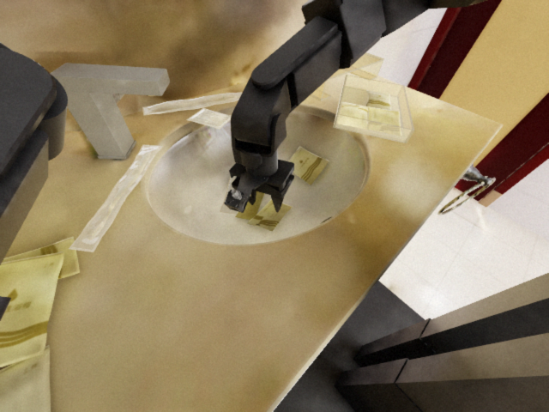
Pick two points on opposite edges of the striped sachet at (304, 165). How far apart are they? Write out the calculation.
True size ≈ 6.9 cm
Edge pixels: (297, 175), (313, 154)
Size in the image = sqrt((313 - 297)^2 + (175 - 154)^2) = 26 px
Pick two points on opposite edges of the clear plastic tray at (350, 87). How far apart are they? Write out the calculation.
True size ≈ 15.6 cm
Edge pixels: (339, 100), (411, 115)
Size in the image = sqrt((411 - 339)^2 + (115 - 100)^2) = 74 px
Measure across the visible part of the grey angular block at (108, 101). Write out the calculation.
True size ≈ 14.1 cm
Edge pixels: (105, 158), (110, 65)
Size in the image = sqrt((110 - 105)^2 + (158 - 65)^2) = 93 px
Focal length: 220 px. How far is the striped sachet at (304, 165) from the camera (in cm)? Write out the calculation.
Depth = focal length * true size / size in the image = 220 * 6.9 / 26 = 58.4 cm
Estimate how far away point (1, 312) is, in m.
0.117
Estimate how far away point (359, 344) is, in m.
0.696
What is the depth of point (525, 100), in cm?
112.1
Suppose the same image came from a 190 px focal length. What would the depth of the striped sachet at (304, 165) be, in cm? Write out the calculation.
Depth = focal length * true size / size in the image = 190 * 6.9 / 26 = 50.4 cm
